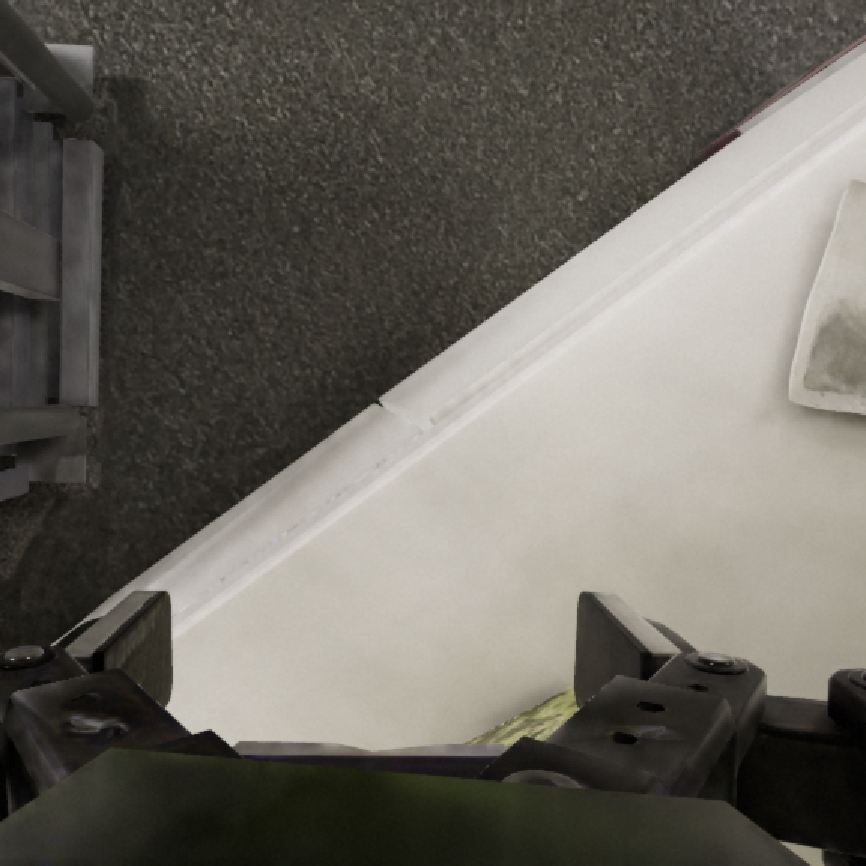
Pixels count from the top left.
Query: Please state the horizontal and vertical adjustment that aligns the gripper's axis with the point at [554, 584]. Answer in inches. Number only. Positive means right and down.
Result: (+2.5, +0.8)
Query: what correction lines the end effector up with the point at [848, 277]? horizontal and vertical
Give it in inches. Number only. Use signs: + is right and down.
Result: (+6.4, -3.4)
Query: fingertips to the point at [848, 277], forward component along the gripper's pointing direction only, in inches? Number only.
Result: 4.4
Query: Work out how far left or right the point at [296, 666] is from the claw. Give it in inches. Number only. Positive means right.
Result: -1.0
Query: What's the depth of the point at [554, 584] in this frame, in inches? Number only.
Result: 10.7
